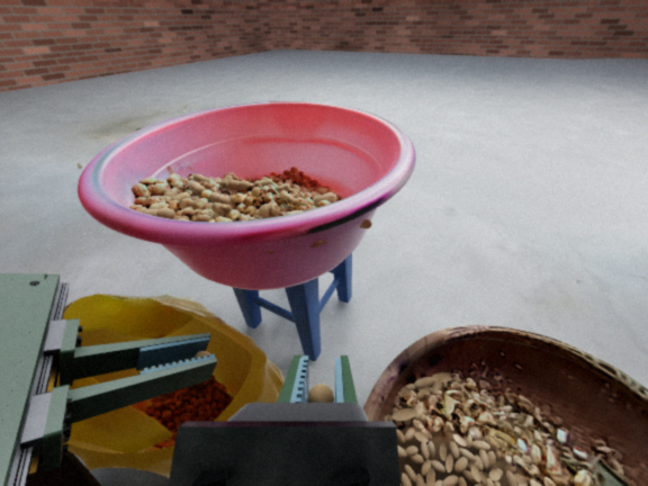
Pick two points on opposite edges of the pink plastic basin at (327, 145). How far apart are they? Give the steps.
Real span ≈ 29.4 cm
Edge pixels: (79, 195), (393, 195)
Span in the image = 393 - 79 = 314 px
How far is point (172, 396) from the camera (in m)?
0.452
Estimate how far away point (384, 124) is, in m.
0.380
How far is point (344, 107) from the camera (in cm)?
44.7
